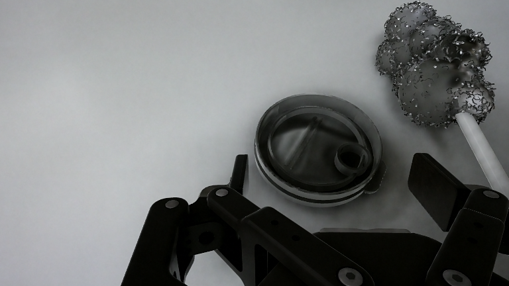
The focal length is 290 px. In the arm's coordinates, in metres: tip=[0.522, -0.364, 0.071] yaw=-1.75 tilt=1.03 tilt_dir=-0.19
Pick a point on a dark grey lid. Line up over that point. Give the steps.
Dark grey lid: at (306, 146)
Where the gripper would land: (318, 173)
Offset right in the picture ≈ -0.006 m
Offset up in the picture ≈ 0.020 m
Picture right, in the arm's axes = (cos(yaw), sin(yaw)) = (cos(-1.75), sin(-1.75)) = (-0.178, -0.984)
Picture up, in the arm's axes = (-sin(yaw), cos(yaw)) = (0.984, -0.178)
Move = offset right * picture right + offset up * picture up = -0.006 * (-0.178, -0.984) + 0.020 * (0.984, -0.178) = (0.021, 0.002) m
New position = tip + move = (0.522, -0.364) + (0.021, 0.002) = (0.543, -0.362) m
Distance to move = sqrt(0.021^2 + 0.002^2) = 0.021 m
Lined up already (within 0.02 m)? 0.021 >= 0.02, so no
